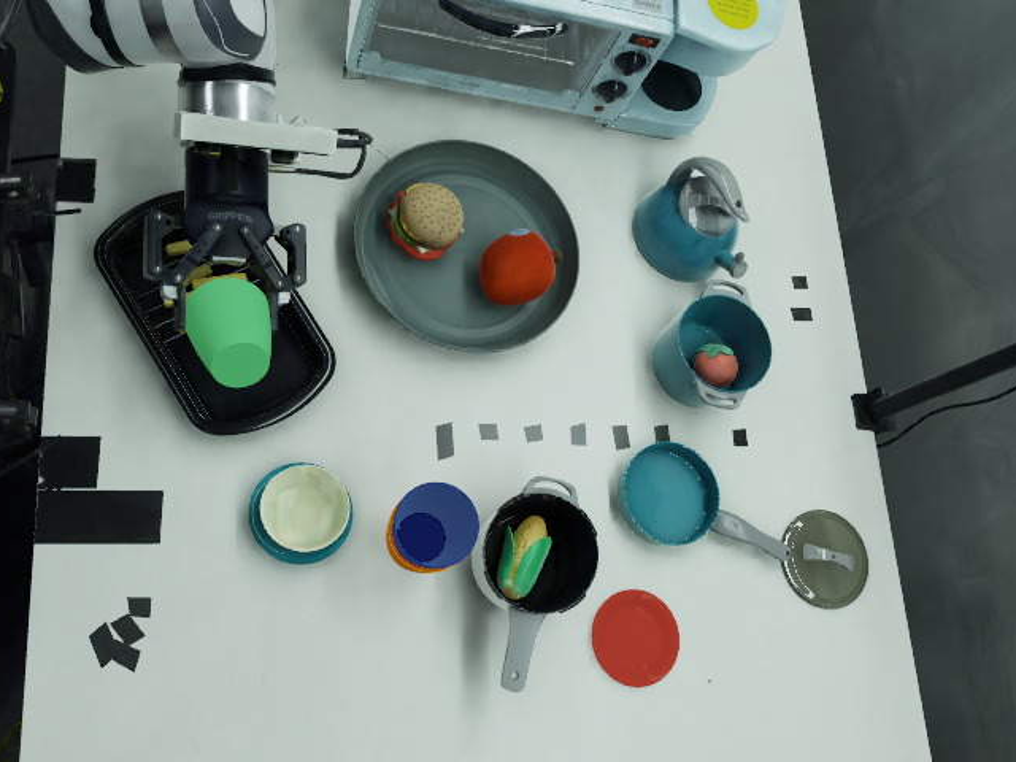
width (the green cup at <242, 356>) - 74 mm
the toy hamburger at <437, 224> breadth - 81 mm
the green cup at <242, 356> depth from viewpoint - 896 mm
nearest to cam (the teal kettle at <685, 264>|the toy corn at <529, 538>) - The toy corn
